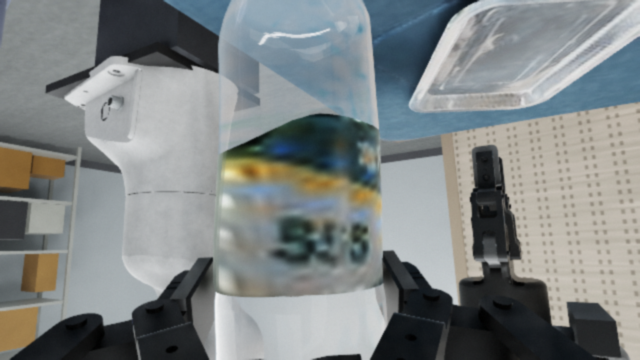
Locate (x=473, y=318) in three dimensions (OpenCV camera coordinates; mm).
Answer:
(44, 40, 107)

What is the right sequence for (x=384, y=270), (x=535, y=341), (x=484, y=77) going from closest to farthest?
(x=535, y=341)
(x=384, y=270)
(x=484, y=77)

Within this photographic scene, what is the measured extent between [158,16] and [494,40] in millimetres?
357

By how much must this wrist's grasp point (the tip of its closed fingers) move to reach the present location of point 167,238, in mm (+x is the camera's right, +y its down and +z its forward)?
(-150, 21, 237)

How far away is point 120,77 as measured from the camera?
0.418 metres

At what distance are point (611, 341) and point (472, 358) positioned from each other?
248 mm

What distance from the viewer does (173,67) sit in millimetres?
407

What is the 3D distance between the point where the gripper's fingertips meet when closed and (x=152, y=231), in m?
0.289

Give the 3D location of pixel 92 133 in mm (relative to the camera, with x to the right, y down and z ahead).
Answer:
(-280, -57, 459)

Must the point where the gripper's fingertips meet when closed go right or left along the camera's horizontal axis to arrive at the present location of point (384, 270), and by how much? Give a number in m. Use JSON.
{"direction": "right", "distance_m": 0.033}

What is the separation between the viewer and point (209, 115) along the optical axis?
1.411 feet

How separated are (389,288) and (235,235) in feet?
0.184

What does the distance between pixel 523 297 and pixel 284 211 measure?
281 mm

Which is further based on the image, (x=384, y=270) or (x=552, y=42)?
(x=552, y=42)

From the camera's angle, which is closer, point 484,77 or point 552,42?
point 552,42

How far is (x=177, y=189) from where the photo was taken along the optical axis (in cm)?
40.1

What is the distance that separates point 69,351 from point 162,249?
31.8 centimetres

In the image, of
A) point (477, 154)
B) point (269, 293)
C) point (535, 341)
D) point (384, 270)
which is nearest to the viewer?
point (535, 341)

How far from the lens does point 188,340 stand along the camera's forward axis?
83 mm

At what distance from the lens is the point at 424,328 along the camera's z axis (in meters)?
0.085

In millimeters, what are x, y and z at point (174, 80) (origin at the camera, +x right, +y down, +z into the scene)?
(-159, -109, 408)

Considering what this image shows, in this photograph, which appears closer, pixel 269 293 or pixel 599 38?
pixel 269 293

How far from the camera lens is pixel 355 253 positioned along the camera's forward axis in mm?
124

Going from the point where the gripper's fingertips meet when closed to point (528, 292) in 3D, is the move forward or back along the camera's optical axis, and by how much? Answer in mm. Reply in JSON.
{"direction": "forward", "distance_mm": 161}

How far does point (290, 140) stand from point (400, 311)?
0.213ft

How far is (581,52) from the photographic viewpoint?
401 mm

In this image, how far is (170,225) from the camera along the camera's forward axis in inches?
15.44
